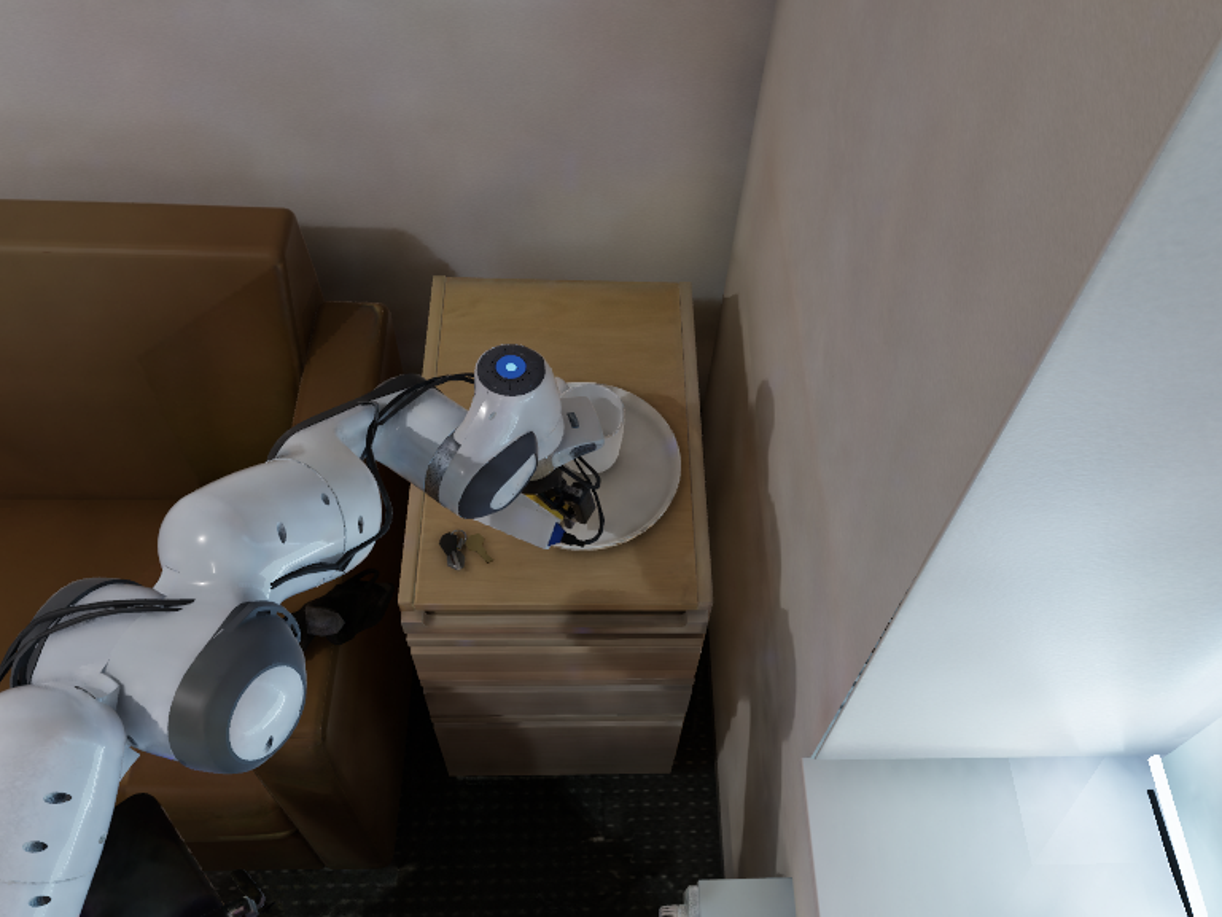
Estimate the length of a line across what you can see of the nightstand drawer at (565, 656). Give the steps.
Physical span ≈ 38.2 cm
Edge pixels: (412, 656), (698, 656)
Apparent span = 698 - 412 = 286 px
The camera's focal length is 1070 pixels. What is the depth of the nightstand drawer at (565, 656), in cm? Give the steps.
Depth = focal length · physical span / apparent span = 1070 · 38.2 / 286 = 142.9 cm
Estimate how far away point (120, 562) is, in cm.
164.2
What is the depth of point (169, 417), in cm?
161.0
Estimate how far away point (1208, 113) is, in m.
0.479
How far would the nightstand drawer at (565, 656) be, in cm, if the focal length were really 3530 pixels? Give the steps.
Depth = focal length · physical span / apparent span = 3530 · 38.2 / 286 = 471.5 cm
